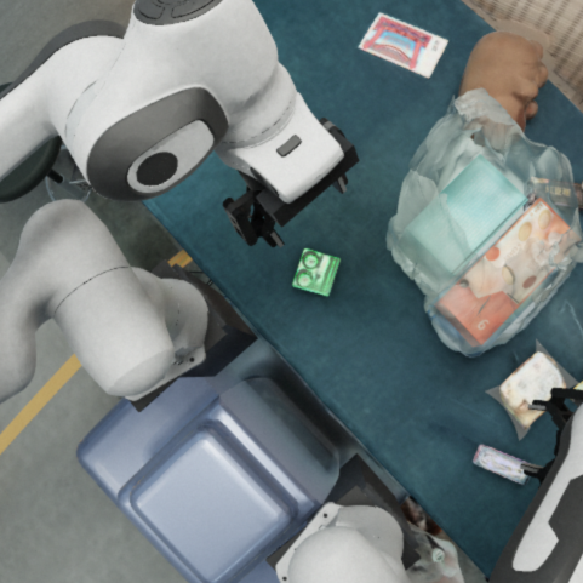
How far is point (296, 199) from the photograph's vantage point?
50.9cm

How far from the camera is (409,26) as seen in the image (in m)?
1.07

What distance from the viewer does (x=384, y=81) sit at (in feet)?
3.48

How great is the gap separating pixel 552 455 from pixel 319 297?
0.49 m

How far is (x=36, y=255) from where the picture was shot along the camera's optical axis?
0.64 metres

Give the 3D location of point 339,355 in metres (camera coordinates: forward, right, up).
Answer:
(1.003, 0.080, -0.106)

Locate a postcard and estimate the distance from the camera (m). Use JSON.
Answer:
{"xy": [383, 44], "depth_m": 1.071}

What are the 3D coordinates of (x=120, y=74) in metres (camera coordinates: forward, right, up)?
(0.395, -0.119, 0.151)

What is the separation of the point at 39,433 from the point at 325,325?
3.979ft

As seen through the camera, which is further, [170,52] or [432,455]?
[432,455]

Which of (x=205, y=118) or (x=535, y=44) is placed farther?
(x=535, y=44)

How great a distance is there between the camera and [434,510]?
3.140 ft

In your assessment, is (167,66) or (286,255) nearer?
(167,66)

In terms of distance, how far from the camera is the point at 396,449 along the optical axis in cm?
97.6

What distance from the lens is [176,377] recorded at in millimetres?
1007

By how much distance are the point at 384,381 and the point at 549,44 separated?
0.87 meters

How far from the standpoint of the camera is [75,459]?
5.781 feet

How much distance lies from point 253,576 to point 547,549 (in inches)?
46.37
